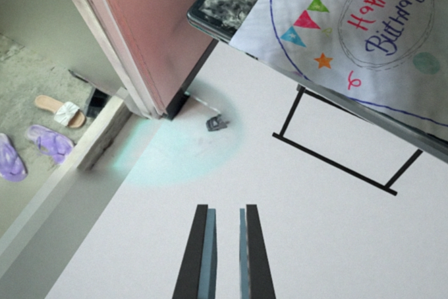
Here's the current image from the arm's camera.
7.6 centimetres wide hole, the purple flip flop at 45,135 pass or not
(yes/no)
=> No
